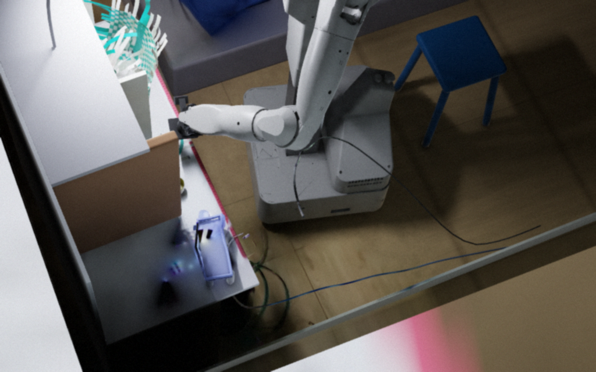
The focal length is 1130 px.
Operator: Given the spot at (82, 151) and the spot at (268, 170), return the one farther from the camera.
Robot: The spot at (268, 170).
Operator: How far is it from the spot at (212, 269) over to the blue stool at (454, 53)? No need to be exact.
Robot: 1.5 m.
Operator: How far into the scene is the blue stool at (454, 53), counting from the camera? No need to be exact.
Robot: 4.3 m.
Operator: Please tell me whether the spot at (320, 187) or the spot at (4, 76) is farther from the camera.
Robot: The spot at (320, 187).
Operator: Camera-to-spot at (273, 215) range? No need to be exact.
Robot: 4.3 m.
